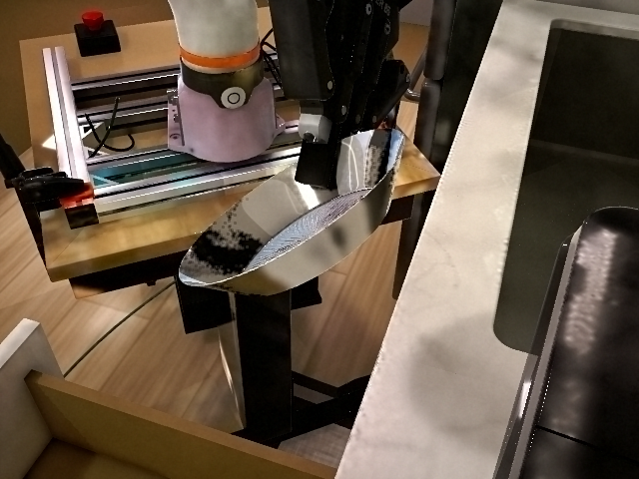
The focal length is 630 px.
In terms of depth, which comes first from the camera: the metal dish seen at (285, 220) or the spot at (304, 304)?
the metal dish seen at (285, 220)
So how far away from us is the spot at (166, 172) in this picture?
980 mm
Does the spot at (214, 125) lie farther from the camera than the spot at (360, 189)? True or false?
true
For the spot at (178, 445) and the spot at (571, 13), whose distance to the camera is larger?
the spot at (571, 13)
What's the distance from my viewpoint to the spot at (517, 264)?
928 mm
